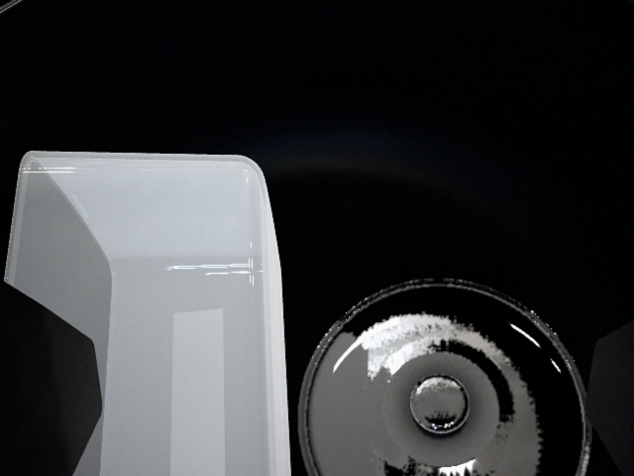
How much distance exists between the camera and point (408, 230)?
0.844 ft

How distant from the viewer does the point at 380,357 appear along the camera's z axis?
0.23 m

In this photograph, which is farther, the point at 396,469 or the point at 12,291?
the point at 396,469

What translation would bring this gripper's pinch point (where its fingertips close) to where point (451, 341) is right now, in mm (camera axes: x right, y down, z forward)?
(40, 15, 130)

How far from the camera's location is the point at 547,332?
9.16 inches

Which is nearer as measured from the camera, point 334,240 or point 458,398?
point 458,398

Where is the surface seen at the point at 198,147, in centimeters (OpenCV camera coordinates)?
(-4.5, -3.4, 26.7)

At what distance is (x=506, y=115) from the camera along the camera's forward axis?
0.750 ft

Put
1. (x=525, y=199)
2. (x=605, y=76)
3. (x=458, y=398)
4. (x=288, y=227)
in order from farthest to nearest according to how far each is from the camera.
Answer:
(x=288, y=227) → (x=525, y=199) → (x=458, y=398) → (x=605, y=76)

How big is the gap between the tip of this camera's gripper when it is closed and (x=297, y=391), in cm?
14.5

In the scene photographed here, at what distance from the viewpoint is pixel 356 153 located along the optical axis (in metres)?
0.27

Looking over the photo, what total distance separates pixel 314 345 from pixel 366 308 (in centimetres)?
2.2

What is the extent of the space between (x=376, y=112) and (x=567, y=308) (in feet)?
0.31

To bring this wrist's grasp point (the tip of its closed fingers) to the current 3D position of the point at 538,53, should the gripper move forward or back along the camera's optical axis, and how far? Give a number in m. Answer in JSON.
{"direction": "forward", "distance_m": 0.098}

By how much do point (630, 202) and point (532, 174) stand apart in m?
0.04

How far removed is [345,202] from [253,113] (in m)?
0.05

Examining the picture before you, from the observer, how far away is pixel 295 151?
271 mm

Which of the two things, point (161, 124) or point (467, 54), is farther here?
point (161, 124)

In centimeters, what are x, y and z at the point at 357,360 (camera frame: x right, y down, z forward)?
(1.3, 4.0, 23.2)

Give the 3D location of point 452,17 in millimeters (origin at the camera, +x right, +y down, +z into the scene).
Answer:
(39, -64, 204)

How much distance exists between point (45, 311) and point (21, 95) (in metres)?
0.15

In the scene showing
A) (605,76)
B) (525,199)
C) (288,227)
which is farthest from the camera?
(288,227)

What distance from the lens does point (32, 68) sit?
207 millimetres

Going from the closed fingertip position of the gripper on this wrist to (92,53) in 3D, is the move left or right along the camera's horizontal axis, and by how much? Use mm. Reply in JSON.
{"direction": "left", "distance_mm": 72}

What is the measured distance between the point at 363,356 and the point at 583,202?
8.8 cm

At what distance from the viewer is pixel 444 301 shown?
237 mm

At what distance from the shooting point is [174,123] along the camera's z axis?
0.839 feet
